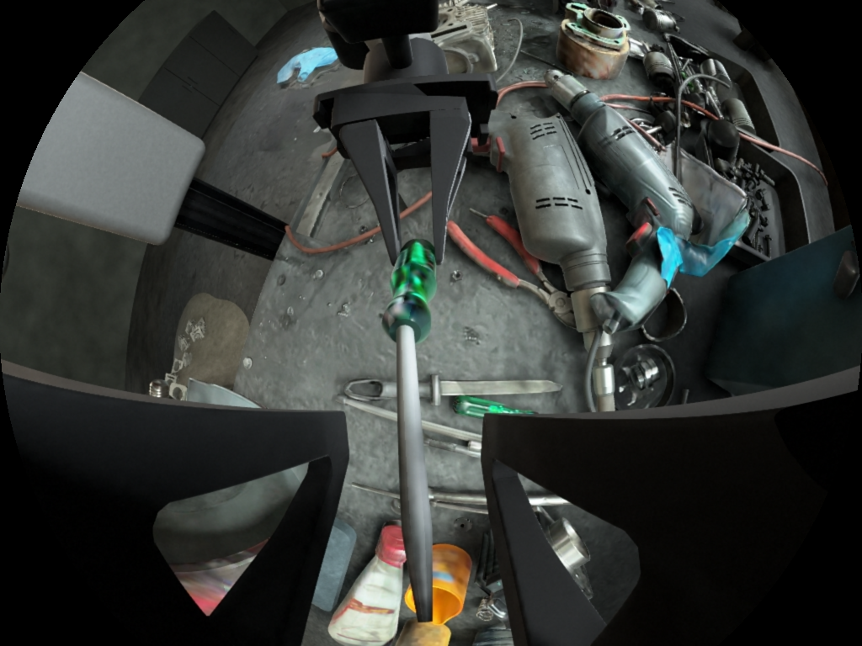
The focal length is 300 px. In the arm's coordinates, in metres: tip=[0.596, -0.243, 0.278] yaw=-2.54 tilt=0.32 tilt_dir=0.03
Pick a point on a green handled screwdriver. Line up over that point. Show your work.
Green handled screwdriver: at (410, 288)
Spot straight below the gripper: (486, 370)
Error right in the picture ~ -0.013 m
Error up in the picture ~ 0.046 m
Picture right, in the arm's axes = (cos(yaw), sin(yaw)) = (cos(-2.54), sin(-2.54)) = (-0.824, -0.566)
Picture up, in the arm's axes = (-sin(yaw), cos(yaw)) = (0.566, -0.824)
Move = error right * picture right + error up * picture up = -0.013 * (-0.824, -0.566) + 0.046 * (0.566, -0.824) = (0.037, -0.031) m
New position = tip + move = (0.596, -0.243) + (0.037, -0.031) = (0.633, -0.274) m
Distance to move = sqrt(0.037**2 + (-0.031)**2) = 0.048 m
Already lined up (within 0.02 m)? 0.048 >= 0.02, so no
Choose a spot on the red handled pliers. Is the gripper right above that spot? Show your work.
Red handled pliers: at (568, 319)
Spot straight below the gripper: (486, 370)
Error right in the picture ~ 0.080 m
Error up in the picture ~ 0.048 m
Picture right, in the arm's axes = (cos(yaw), sin(yaw)) = (cos(-2.54), sin(-2.54)) = (-0.824, -0.566)
Picture up, in the arm's axes = (-sin(yaw), cos(yaw)) = (0.566, -0.824)
Move = error right * picture right + error up * picture up = 0.080 * (-0.824, -0.566) + 0.048 * (0.566, -0.824) = (-0.039, -0.085) m
New position = tip + move = (0.596, -0.243) + (-0.039, -0.085) = (0.557, -0.328) m
Distance to move = sqrt((-0.039)**2 + (-0.085)**2) = 0.094 m
Lined up (within 0.02 m)? 0.094 >= 0.02, so no
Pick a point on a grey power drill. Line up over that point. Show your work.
Grey power drill: at (640, 190)
Spot straight below the gripper: (486, 370)
Error right in the picture ~ 0.159 m
Error up in the picture ~ 0.165 m
Picture right, in the arm's axes = (cos(yaw), sin(yaw)) = (cos(-2.54), sin(-2.54)) = (-0.824, -0.566)
Picture up, in the arm's axes = (-sin(yaw), cos(yaw)) = (0.566, -0.824)
Move = error right * picture right + error up * picture up = 0.159 * (-0.824, -0.566) + 0.165 * (0.566, -0.824) = (-0.038, -0.226) m
New position = tip + move = (0.596, -0.243) + (-0.038, -0.226) = (0.558, -0.469) m
Distance to move = sqrt((-0.038)**2 + (-0.226)**2) = 0.229 m
Already lined up (within 0.02 m)? 0.229 >= 0.02, so no
